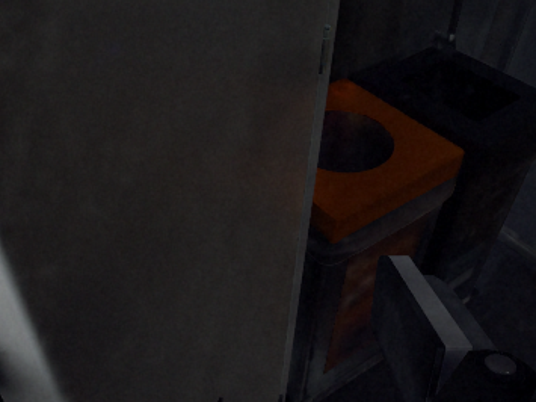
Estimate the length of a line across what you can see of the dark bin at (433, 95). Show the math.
Actual size ≈ 34.3 cm
Edges: (381, 69), (529, 143)
Apparent size = √((529 - 381)² + (143 - 69)²) = 165 px
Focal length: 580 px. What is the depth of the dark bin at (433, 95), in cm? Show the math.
Distance = focal length · actual size / apparent size = 580 · 34.3 / 165 = 120.6 cm
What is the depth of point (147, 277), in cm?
16.4
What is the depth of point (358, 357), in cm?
146.1
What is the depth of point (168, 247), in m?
0.180
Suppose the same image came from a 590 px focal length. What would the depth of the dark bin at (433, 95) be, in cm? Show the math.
Distance = focal length · actual size / apparent size = 590 · 34.3 / 165 = 122.6 cm
